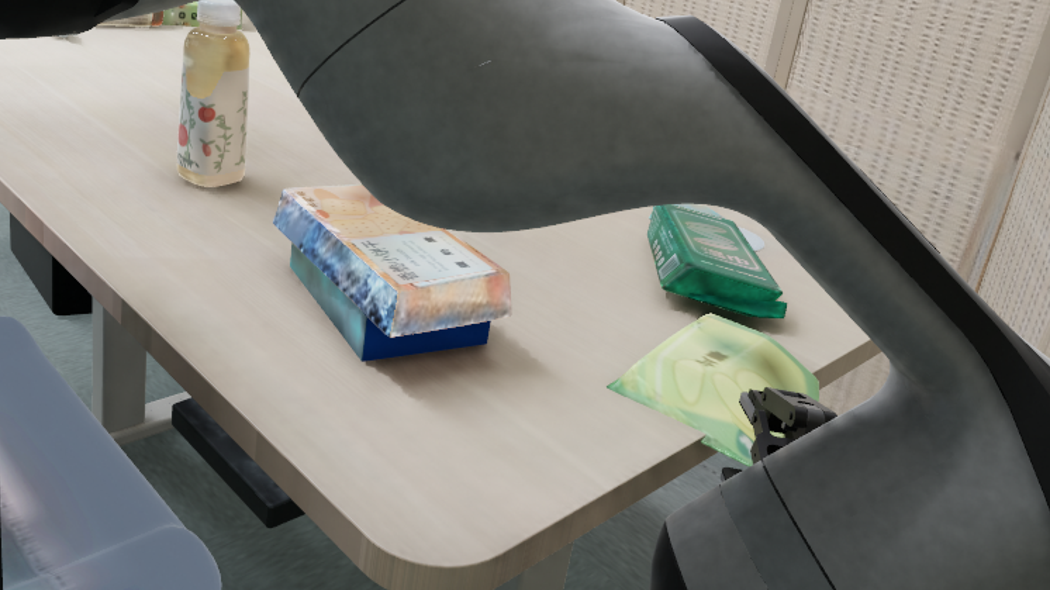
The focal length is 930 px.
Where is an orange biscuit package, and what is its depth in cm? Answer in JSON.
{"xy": [418, 289], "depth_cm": 63.4}
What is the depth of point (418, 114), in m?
0.30
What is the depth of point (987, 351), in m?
0.30
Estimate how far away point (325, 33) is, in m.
0.30
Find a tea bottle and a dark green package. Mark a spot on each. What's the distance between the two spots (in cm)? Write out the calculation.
Tea bottle: at (206, 96), depth ≈ 89.5 cm
Dark green package: at (701, 240), depth ≈ 87.4 cm
Difference in the image plane ≈ 49.3 cm
Depth difference = 89.5 − 87.4 = 2.1 cm
Total distance = √(difference in the image plane² + depth difference²) = √(49.3² + 2.1²) = 49.3 cm
